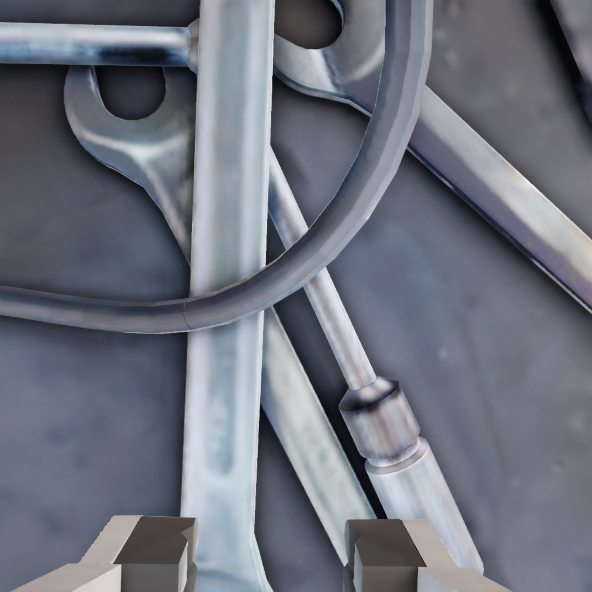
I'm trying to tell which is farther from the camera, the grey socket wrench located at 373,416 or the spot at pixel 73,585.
The grey socket wrench located at 373,416
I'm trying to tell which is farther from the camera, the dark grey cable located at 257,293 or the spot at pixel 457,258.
The spot at pixel 457,258
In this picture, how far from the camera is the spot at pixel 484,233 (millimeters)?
121 mm
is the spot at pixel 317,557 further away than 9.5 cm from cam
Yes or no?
Yes
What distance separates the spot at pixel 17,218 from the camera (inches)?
4.4 in
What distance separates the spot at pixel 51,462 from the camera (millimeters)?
114 mm
